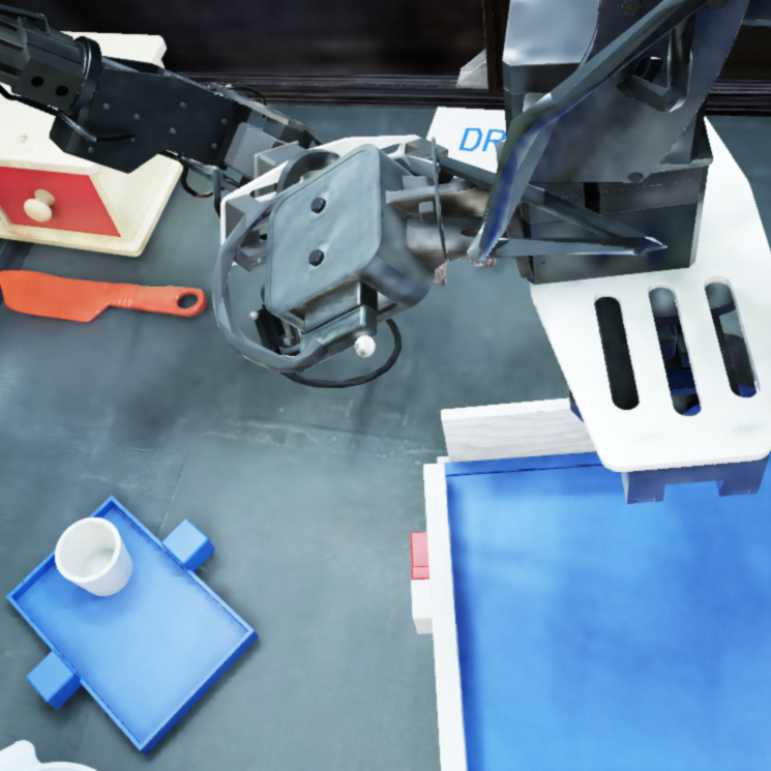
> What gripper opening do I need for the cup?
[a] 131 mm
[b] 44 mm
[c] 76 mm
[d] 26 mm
b
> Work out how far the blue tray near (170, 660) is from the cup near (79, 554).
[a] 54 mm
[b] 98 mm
b
